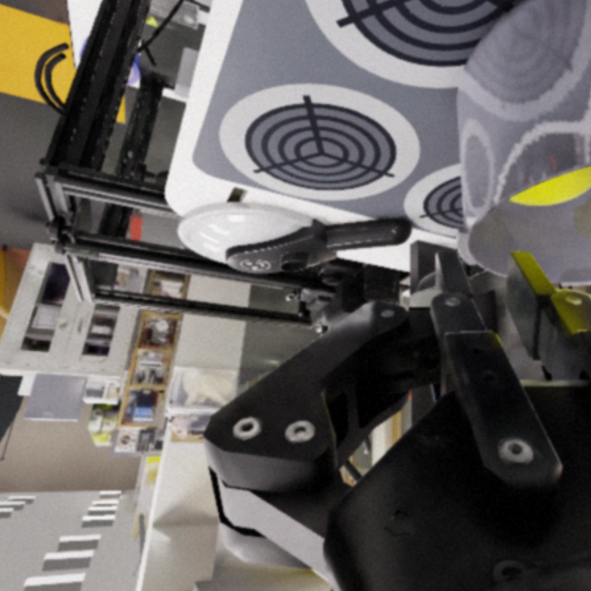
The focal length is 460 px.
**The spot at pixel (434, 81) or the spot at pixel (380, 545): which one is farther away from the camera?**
spot at pixel (434, 81)

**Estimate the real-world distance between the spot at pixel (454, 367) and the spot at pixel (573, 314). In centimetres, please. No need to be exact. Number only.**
4

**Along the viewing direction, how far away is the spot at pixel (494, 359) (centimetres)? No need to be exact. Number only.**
9

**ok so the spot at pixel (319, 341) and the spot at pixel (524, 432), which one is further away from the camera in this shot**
spot at pixel (319, 341)

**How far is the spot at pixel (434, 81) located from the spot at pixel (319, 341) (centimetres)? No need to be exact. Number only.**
16

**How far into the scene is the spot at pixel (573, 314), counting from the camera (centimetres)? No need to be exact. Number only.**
11

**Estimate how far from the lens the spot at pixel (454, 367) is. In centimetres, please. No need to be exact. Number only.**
9

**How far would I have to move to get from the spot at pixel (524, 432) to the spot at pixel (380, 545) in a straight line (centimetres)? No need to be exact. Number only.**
3

